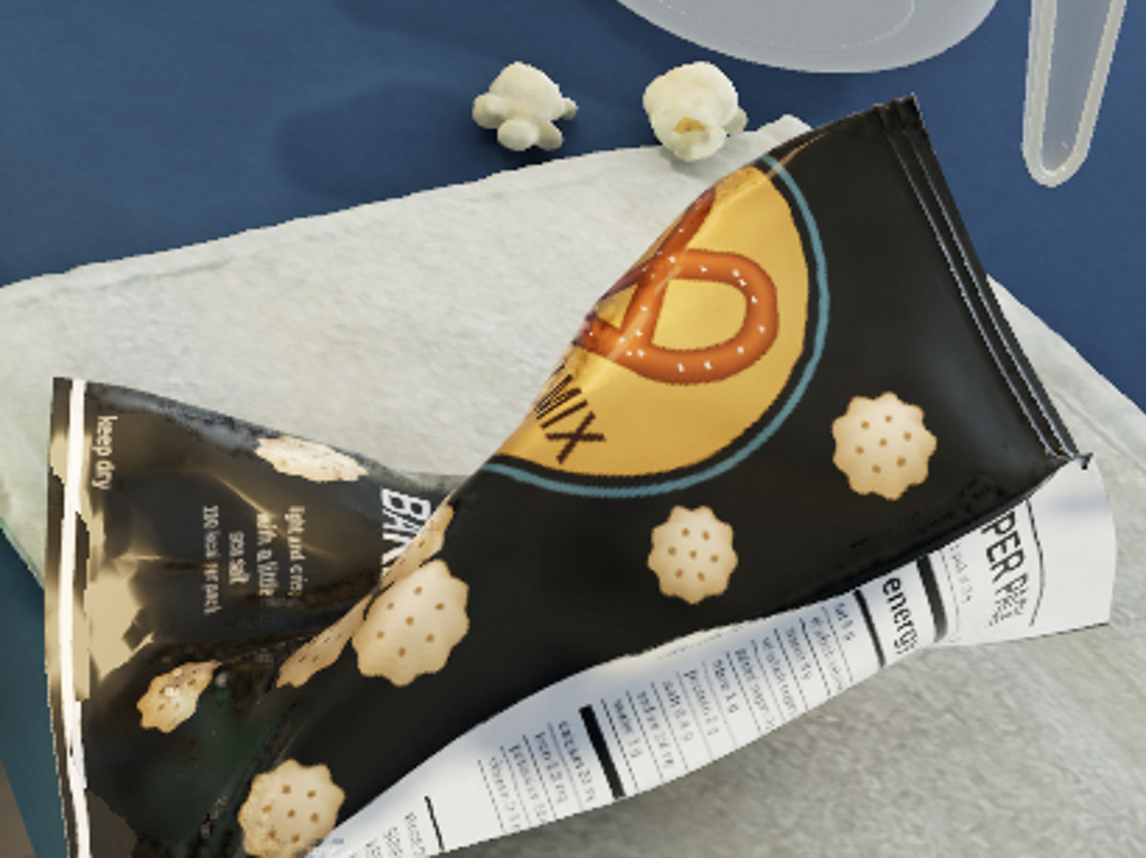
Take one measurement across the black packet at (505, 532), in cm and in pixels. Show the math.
Real span ≈ 16.6 cm
Opposite edges: (47, 685), (1028, 358)
Apparent span = √((1028 − 47)² + (685 − 358)²) = 1034 px
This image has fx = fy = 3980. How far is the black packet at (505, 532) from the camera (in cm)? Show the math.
Depth = focal length × real span ÷ apparent span = 3980 × 16.6 ÷ 1034 = 63.9 cm
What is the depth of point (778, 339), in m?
0.62
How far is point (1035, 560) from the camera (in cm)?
64.0
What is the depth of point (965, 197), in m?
0.84
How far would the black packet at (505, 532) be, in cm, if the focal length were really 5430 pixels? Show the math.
Depth = focal length × real span ÷ apparent span = 5430 × 16.6 ÷ 1034 = 87.2 cm
